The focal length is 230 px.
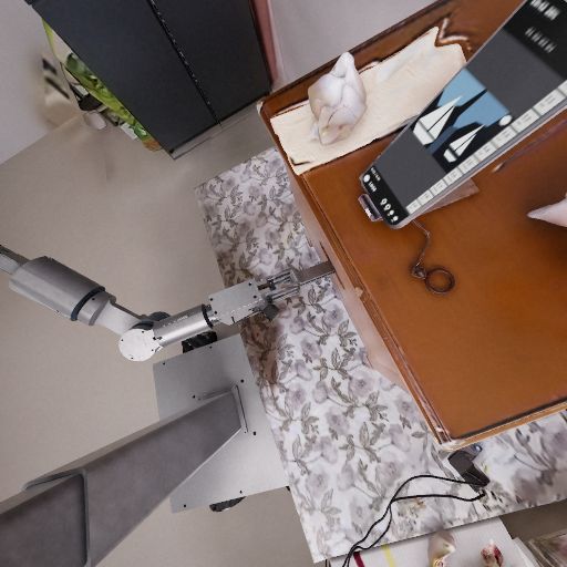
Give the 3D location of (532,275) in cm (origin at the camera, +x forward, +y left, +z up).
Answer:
(22.2, -24.2, 0.8)

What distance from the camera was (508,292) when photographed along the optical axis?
223mm

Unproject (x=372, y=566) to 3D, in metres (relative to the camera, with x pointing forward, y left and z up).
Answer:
(0.579, -0.227, -0.719)

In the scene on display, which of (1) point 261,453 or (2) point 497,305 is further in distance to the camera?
(1) point 261,453

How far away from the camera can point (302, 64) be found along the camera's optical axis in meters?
1.199

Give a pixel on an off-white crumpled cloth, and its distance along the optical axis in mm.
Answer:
[331,101], 288 mm

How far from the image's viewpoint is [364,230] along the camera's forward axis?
26.8cm

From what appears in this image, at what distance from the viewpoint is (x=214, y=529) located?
3.587ft

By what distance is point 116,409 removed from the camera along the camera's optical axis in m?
1.355

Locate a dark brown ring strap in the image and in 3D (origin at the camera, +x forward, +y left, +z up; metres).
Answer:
[419, 271], at (0.237, -0.141, 0.012)

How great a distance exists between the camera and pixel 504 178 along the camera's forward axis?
0.249 meters

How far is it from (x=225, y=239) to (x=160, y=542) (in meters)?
1.530

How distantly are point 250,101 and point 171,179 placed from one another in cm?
78.8

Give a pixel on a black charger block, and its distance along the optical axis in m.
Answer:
[464,462], 0.528 m

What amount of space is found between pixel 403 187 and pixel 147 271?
166.7cm

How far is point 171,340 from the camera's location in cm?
37.6

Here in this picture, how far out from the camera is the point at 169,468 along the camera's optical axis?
0.509 m

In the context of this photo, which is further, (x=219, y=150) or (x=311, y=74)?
(x=219, y=150)

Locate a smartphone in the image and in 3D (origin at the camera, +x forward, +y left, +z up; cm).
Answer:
(502, 109), at (16.6, -15.9, 12.7)

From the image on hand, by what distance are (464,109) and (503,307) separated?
180 millimetres

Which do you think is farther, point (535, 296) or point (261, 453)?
point (261, 453)

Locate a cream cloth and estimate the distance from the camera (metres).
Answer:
(429,74), 0.285 metres
